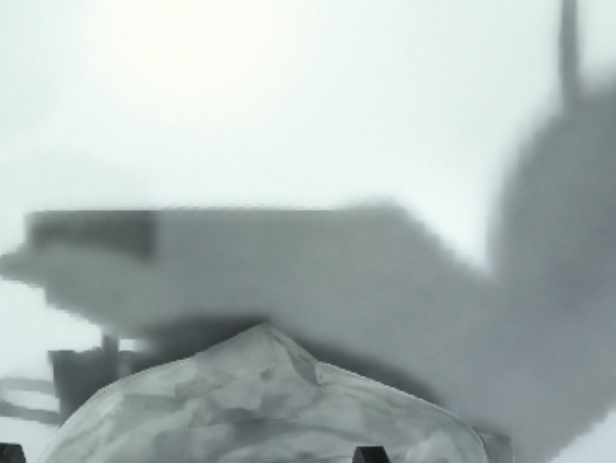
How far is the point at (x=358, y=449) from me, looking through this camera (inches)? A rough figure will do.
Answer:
5 in
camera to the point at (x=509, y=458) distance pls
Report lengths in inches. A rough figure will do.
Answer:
11 in
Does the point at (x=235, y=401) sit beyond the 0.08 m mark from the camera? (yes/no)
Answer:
yes
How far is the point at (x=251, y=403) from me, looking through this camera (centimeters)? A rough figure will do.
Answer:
19 cm
